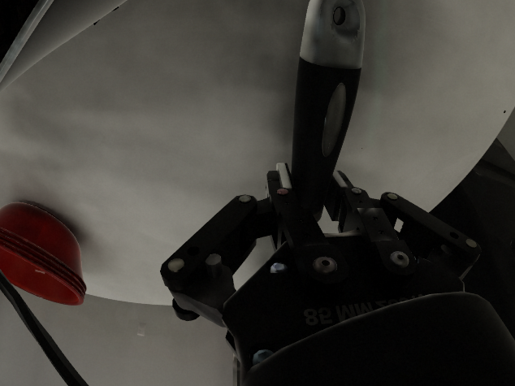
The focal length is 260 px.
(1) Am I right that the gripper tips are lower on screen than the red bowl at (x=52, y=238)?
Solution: No
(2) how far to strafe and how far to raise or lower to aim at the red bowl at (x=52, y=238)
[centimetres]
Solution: 23.5 cm to the left, 6.6 cm down
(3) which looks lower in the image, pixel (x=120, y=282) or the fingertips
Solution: Pixel (x=120, y=282)
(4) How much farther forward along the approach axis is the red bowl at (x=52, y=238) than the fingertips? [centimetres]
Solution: Roughly 0.8 cm
